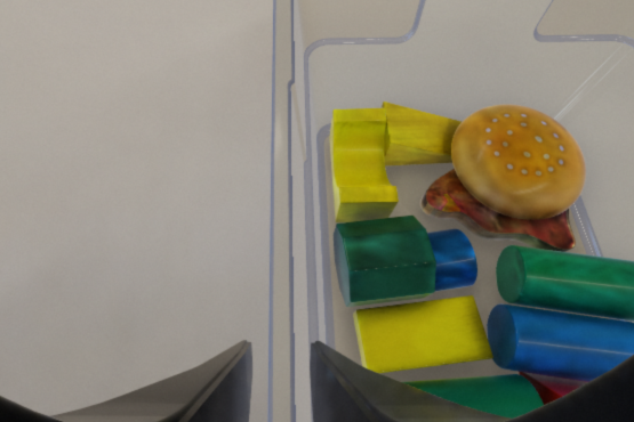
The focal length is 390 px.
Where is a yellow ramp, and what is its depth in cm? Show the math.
Position in the image: (401, 131)
Opposite edges: (421, 110), (423, 164)
Size in pixels = √((423 - 421)² + (164 - 110)²) = 54 px
Physical size ≈ 3.3 cm
Depth = focal length · physical size / size in pixels = 390 · 3.3 / 54 = 23.8 cm
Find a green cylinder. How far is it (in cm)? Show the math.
Position in the image: (538, 276)
Opposite edges: (573, 312), (581, 254)
Size in pixels = √((581 - 573)² + (312 - 254)²) = 59 px
Physical size ≈ 2.8 cm
Depth = focal length · physical size / size in pixels = 390 · 2.8 / 59 = 18.5 cm
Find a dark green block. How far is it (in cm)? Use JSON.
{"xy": [371, 277], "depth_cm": 17.5}
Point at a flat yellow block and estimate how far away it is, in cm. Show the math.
Position in the image: (442, 342)
Opposite edges: (357, 342), (483, 326)
Size in pixels = √((483 - 357)² + (342 - 326)²) = 127 px
Physical size ≈ 6.1 cm
Depth = focal length · physical size / size in pixels = 390 · 6.1 / 127 = 18.7 cm
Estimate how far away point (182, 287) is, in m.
0.214
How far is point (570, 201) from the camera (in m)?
0.205
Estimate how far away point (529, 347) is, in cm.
16.9
